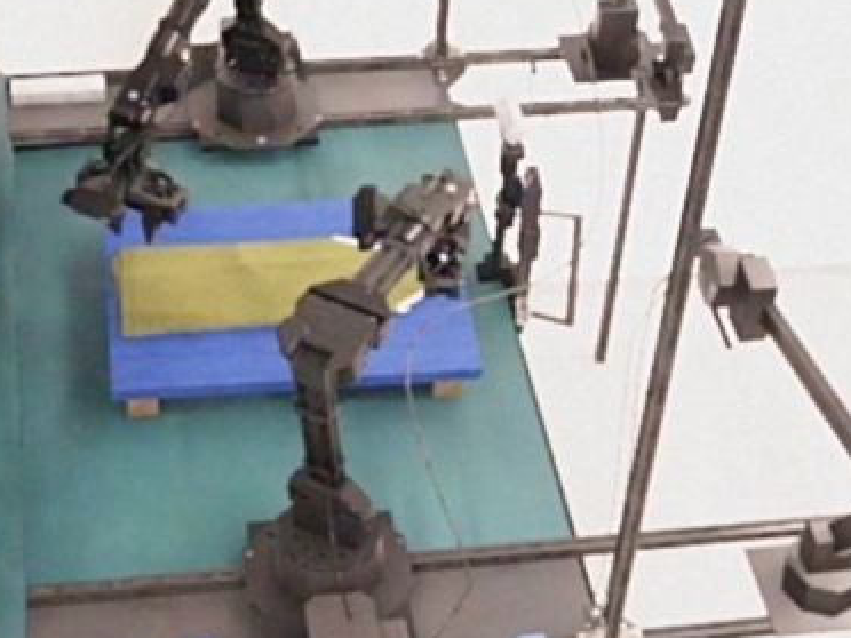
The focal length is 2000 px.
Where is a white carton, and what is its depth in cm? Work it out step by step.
Position in the image: (42, 90)
Opposite edges: (11, 92), (102, 87)
Apparent span = √((102 − 11)² + (92 − 87)²) = 91 px
Real span ≈ 14.2 cm
Distance from the camera = focal length × real span / apparent span = 2000 × 14.2 / 91 = 312.1 cm
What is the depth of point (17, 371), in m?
2.722
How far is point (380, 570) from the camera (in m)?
2.437
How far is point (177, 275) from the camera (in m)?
2.776
